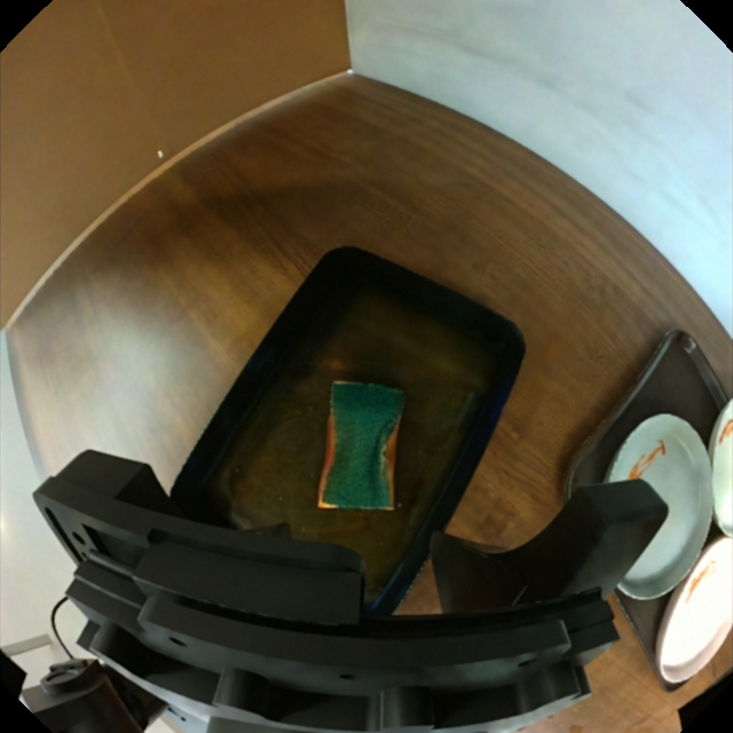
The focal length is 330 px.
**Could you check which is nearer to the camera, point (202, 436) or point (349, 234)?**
point (202, 436)

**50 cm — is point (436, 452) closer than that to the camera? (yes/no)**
yes

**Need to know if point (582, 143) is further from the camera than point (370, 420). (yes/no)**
yes

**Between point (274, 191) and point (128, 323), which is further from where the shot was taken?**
point (274, 191)

